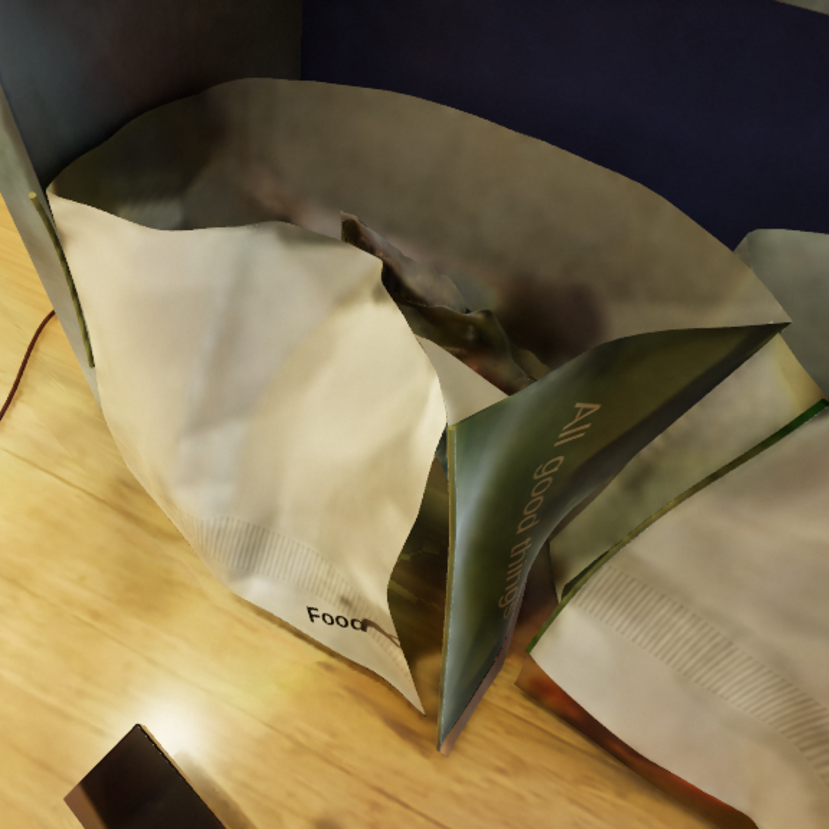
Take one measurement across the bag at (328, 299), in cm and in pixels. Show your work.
True size ≈ 57.8 cm
Opposite edges: (116, 131), (587, 505)
Apparent size = √((587 − 116)² + (505 − 131)²) = 601 px
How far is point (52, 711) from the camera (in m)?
0.68
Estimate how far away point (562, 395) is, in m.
0.44
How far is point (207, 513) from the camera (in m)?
0.64
